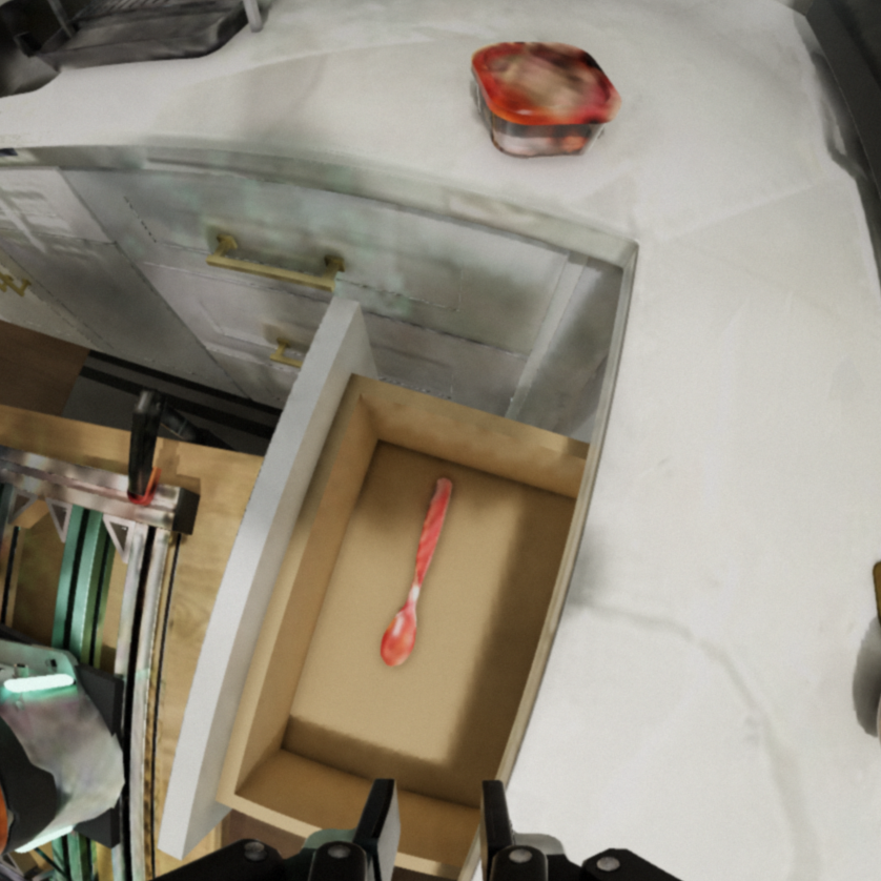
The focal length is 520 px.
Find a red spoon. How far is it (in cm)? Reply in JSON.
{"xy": [390, 649], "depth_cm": 40.9}
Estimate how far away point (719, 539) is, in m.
0.25
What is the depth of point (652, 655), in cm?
23.0
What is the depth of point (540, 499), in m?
0.45
